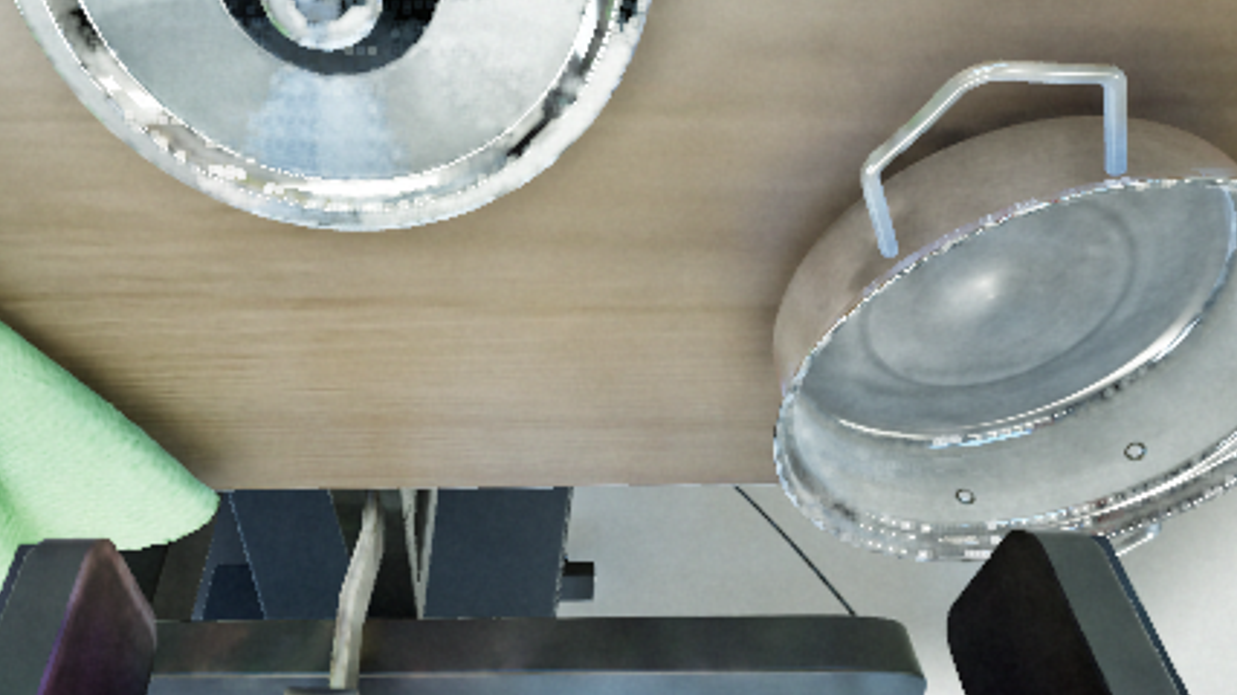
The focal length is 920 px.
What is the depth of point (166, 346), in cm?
19.9
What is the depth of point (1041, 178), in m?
0.14
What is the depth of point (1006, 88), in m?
0.16
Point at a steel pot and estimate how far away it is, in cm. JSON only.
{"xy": [945, 305], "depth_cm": 18.8}
